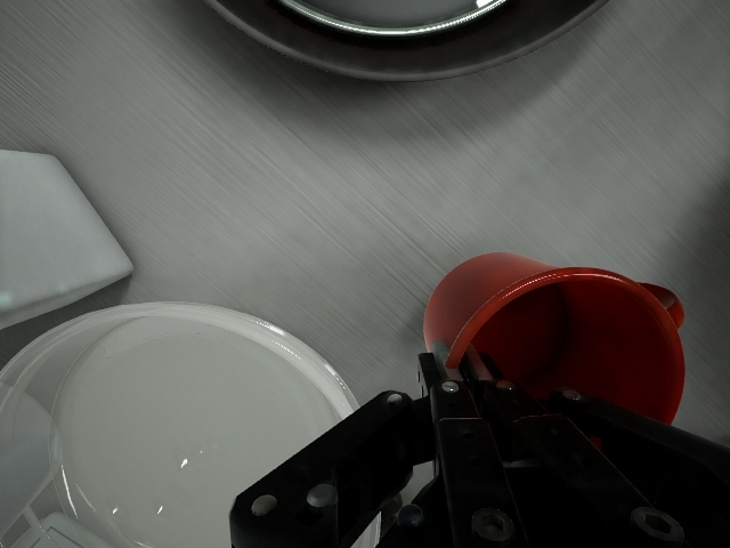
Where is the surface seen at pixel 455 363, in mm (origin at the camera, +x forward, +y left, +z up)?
(134, -32, -31)

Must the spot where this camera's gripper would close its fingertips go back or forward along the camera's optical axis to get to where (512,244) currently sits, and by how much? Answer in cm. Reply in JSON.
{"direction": "forward", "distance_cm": 10.5}

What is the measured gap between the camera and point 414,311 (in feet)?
0.925

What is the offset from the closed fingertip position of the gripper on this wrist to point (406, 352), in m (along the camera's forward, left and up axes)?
(0.124, 0.004, -0.021)

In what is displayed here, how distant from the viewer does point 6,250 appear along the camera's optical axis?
20.2cm

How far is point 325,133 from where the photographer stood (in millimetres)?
259

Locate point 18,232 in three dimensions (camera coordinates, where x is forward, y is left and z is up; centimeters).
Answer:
(21.3, 19.1, 2.3)

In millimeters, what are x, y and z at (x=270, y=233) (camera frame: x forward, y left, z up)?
(274, 67, 29)

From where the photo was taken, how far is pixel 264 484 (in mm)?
83

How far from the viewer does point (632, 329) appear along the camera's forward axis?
0.502 ft

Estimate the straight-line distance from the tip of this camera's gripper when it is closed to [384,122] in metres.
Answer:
0.167

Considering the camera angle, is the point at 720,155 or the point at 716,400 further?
the point at 716,400

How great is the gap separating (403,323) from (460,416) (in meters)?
0.180

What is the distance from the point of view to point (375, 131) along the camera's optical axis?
0.845ft

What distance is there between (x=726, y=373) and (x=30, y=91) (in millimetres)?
529

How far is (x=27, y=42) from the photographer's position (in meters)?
0.254

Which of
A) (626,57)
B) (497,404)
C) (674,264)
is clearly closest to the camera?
(497,404)

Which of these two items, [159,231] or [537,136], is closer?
[537,136]

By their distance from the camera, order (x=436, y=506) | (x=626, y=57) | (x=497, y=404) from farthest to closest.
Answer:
(x=626, y=57), (x=497, y=404), (x=436, y=506)

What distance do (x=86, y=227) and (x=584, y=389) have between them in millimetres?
313

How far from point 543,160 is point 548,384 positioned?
0.477 ft

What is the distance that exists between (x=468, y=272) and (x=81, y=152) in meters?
0.272

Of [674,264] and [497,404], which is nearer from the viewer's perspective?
[497,404]

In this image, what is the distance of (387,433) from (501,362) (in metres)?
0.133

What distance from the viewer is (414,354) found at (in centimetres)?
28.9

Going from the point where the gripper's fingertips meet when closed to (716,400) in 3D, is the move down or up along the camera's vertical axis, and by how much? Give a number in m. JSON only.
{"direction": "down", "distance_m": 0.056}

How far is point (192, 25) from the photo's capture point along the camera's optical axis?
0.814 ft
